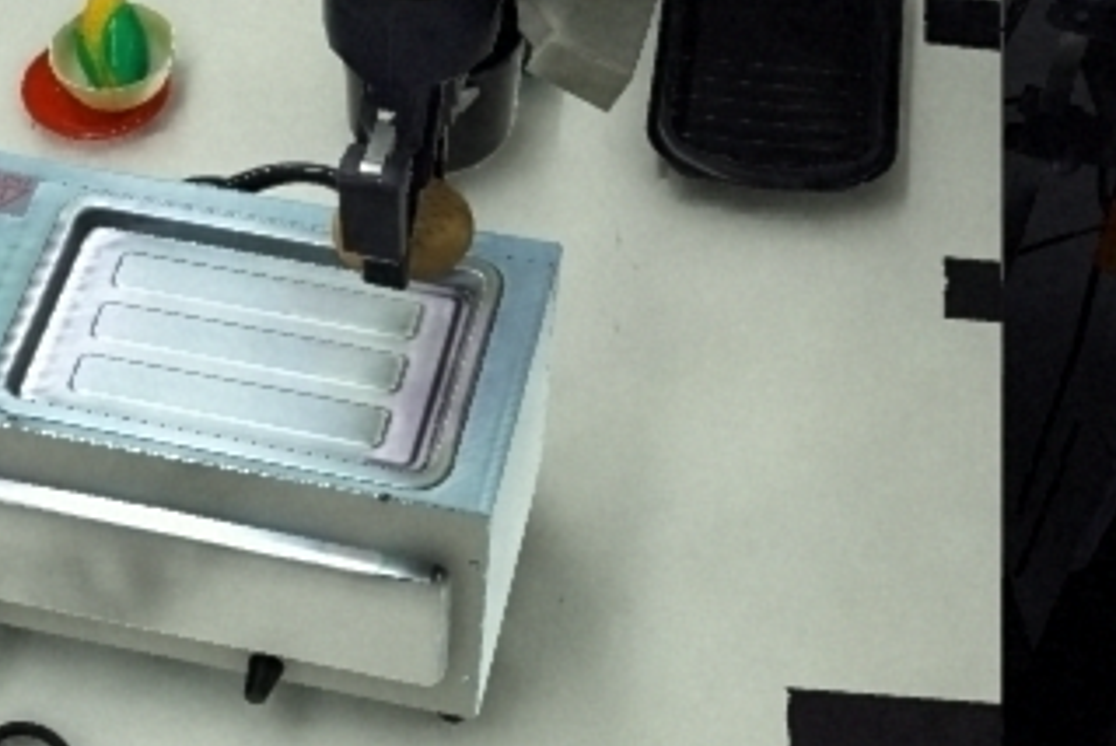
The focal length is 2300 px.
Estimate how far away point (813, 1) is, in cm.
152.8
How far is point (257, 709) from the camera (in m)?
1.242
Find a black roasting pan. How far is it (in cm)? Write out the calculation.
Location: (816, 33)
Edge pixels: (658, 44), (902, 55)
Apparent span = √((902 − 658)² + (55 − 44)²) = 244 px
Real span ≈ 15.4 cm
Depth = focal length × real span ÷ apparent span = 2300 × 15.4 ÷ 244 = 145.2 cm
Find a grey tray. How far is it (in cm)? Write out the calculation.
Location: (386, 397)
Edge pixels: (25, 294), (478, 380)
Apparent span = √((478 − 25)² + (380 − 294)²) = 461 px
Real span ≈ 22.8 cm
Depth = focal length × real span ÷ apparent span = 2300 × 22.8 ÷ 461 = 113.8 cm
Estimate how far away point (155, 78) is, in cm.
145.8
